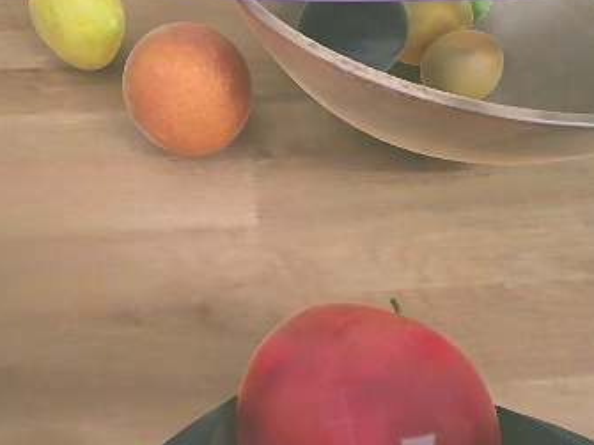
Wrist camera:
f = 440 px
For a two-finger grasp, how wide is the orange fruit seen at [188, 80]?
A: 2.9 in
B: 1.9 in
-> A
Which object has the greater depth, the yellow lemon seen at [68, 27] or the orange fruit seen at [188, 80]?
A: the yellow lemon
B: the orange fruit
-> A
